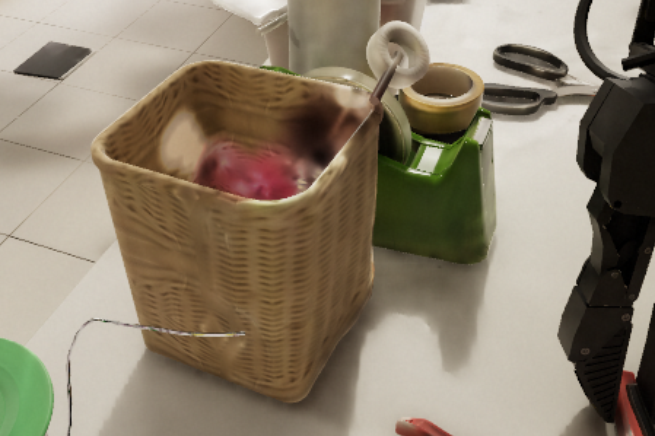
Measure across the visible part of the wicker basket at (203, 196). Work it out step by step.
Real size ≈ 16.8 cm
Edges: (90, 148), (374, 219)
Size in the image = √((374 - 90)² + (219 - 148)²) = 293 px
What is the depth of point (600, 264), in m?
0.365
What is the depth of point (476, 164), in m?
0.457
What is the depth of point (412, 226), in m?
0.506
